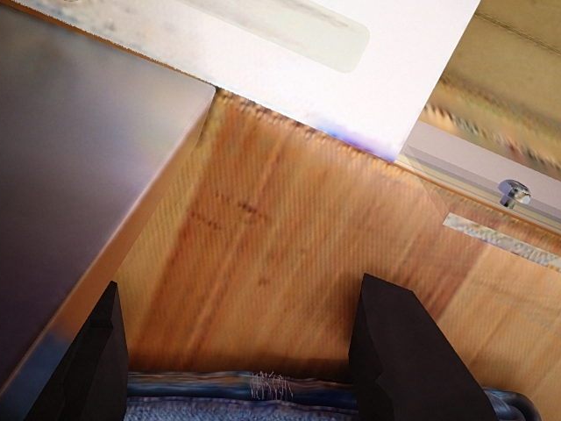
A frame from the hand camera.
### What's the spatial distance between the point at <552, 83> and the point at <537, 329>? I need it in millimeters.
113 millimeters

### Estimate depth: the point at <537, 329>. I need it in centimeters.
13.4 centimeters

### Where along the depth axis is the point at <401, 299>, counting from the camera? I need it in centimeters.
11.7 centimeters

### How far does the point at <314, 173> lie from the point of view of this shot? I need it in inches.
4.7 inches

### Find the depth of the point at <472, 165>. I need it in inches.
6.0 inches

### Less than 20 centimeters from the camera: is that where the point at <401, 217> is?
Yes

